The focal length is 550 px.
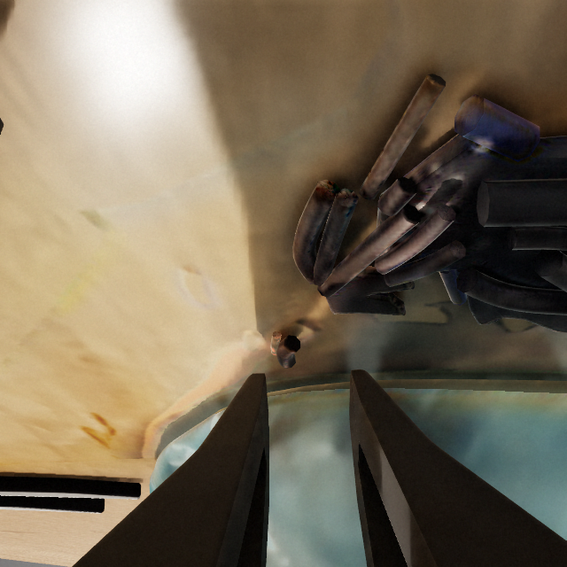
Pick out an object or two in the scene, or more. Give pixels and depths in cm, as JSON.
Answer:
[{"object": "small dark cylinder", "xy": [288, 345], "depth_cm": 11.0}]

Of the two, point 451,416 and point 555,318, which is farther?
point 451,416

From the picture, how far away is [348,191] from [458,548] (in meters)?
0.042

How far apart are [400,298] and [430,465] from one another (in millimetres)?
36

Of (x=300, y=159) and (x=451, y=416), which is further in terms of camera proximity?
(x=451, y=416)

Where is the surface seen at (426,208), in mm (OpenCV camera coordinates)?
(19, -10, 72)

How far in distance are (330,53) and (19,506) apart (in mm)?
252

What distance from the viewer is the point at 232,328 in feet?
0.361

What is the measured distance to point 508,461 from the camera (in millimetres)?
119

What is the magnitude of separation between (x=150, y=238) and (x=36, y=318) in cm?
3.7

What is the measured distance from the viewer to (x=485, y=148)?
0.204 ft

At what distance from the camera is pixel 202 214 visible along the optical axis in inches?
3.08

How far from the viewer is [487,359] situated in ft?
0.417

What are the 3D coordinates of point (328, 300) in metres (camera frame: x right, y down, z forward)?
(0.008, 0.003, 0.096)

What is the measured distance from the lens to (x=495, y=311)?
98 millimetres

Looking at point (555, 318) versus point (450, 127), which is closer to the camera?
point (450, 127)

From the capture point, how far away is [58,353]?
0.119 meters

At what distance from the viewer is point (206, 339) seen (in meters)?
0.114
